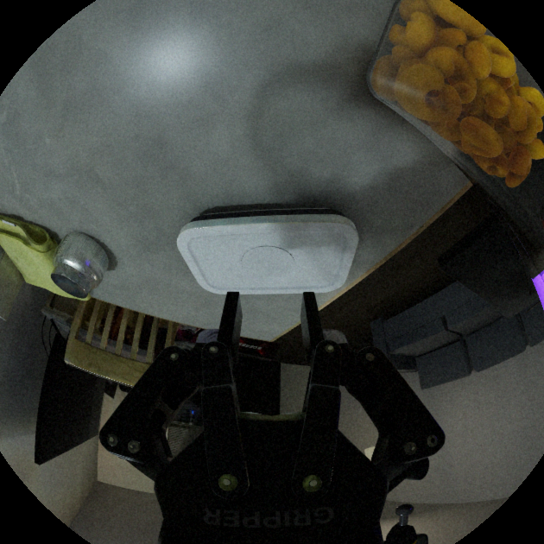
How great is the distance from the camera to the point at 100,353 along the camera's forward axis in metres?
0.604

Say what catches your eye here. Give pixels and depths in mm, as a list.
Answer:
- white lid (298, 242): 185 mm
- wooden chair (78, 349): 560 mm
- silver round jar (86, 264): 208 mm
- silver cylinder (66, 276): 187 mm

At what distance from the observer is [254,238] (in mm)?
183

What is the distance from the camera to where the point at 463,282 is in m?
0.326

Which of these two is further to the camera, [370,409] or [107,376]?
[107,376]

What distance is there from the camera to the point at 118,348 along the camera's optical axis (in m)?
0.647

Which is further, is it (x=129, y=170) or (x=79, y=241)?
(x=79, y=241)

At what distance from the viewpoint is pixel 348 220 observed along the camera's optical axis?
0.554 feet

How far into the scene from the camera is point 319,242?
184 millimetres

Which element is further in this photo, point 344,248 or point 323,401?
point 344,248

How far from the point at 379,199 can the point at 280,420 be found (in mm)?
186

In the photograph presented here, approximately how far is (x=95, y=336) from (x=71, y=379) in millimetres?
386

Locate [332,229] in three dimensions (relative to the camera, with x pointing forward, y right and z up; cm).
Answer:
(16.9, 4.8, 3.3)

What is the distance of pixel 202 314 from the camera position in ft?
1.259

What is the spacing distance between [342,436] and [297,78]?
18.6 centimetres

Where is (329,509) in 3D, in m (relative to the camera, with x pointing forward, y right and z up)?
(0.040, 0.018, -0.074)

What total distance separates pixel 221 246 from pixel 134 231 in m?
0.115

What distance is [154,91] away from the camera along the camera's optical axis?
0.341 ft
